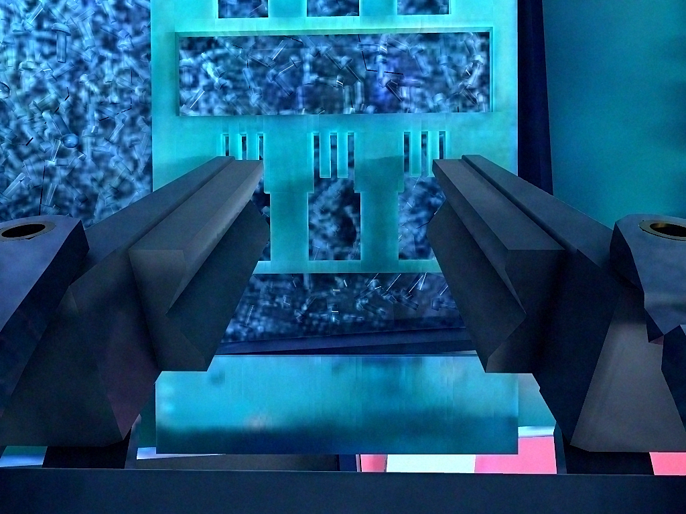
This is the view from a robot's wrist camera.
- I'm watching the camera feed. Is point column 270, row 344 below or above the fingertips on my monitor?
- Point column 270, row 344 appears below the fingertips in the shot.
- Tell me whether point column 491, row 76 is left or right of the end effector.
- Aligning the TCP with point column 491, row 76 requires a shift to the right.
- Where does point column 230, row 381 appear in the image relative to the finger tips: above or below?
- In the image, point column 230, row 381 is below the finger tips.
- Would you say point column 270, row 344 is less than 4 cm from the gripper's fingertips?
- no
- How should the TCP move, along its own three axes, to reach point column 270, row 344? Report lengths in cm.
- The fingertips will meet point column 270, row 344 after a gripper-frame move of 2.6 cm left, 5.5 cm down and 0.7 cm forward.
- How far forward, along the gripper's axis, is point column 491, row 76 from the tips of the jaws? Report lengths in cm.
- The gripper's remaining advance to be level with point column 491, row 76 is 3.3 cm.
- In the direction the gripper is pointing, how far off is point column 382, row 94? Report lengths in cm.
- Ignoring sideways offset, point column 382, row 94 is ahead of the fingertips along the approach axis by 5.1 cm.
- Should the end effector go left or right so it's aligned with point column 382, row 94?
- Point column 382, row 94 is positioned to the gripper's right.
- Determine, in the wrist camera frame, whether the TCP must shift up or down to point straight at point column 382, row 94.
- To be aimed dead at point column 382, row 94, I should move in my camera view up.
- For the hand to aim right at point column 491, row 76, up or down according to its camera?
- As shown by the wrist cam, the gripper reaches point column 491, row 76 in aim by moving up.
